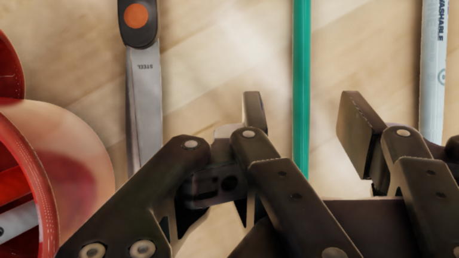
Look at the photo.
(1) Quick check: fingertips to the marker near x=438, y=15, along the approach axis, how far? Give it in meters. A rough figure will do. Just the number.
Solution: 0.02
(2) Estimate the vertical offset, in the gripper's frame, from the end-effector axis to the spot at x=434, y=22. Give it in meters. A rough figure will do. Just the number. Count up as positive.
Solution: +0.03
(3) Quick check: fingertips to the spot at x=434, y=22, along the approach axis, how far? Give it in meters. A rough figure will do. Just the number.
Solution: 0.02
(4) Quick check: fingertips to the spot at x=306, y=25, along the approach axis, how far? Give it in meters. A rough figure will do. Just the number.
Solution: 0.02
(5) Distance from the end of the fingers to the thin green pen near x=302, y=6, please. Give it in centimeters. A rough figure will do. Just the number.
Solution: 5
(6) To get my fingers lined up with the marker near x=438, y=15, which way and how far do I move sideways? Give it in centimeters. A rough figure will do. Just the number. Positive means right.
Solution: +6
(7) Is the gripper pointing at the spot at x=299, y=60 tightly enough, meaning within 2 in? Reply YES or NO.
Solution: YES.
